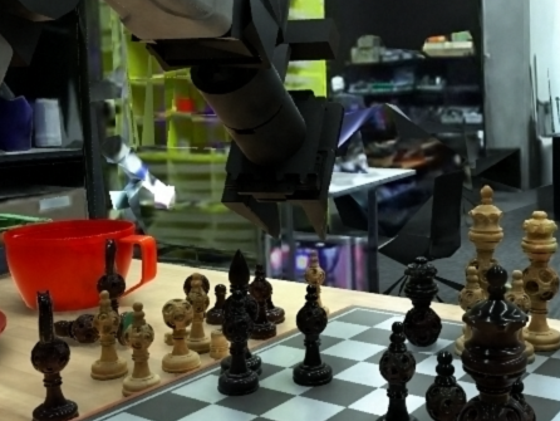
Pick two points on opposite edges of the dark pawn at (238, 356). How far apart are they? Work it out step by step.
True span ≈ 7.0 cm
Opposite edges: (238, 290), (238, 395)
Span in pixels = 395 − 290 = 105 px
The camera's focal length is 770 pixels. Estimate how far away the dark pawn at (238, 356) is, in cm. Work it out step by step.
Depth = focal length × true span ÷ span in pixels = 770 × 7.0 ÷ 105 = 51.3 cm
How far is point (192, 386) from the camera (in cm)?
53.2
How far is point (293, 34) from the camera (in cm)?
65.1
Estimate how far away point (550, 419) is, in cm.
46.6
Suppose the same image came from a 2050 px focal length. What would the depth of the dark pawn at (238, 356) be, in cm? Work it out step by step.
Depth = focal length × true span ÷ span in pixels = 2050 × 7.0 ÷ 105 = 136.7 cm
